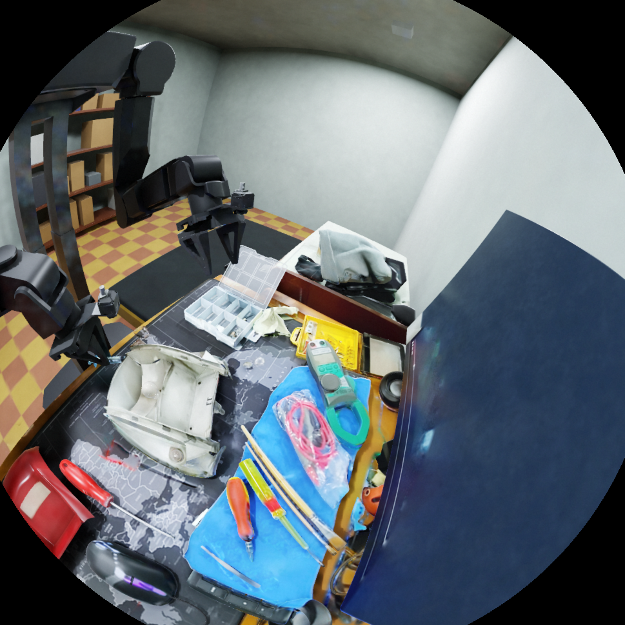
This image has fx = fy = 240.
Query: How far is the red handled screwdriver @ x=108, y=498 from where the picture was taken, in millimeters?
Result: 156 millimeters
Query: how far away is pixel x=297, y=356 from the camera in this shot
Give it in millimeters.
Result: 468 millimeters
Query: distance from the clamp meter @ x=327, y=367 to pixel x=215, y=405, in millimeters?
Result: 195 millimeters
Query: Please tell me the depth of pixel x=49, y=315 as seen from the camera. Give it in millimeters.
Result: 163 millimeters
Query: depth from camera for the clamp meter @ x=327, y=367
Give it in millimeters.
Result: 401 millimeters
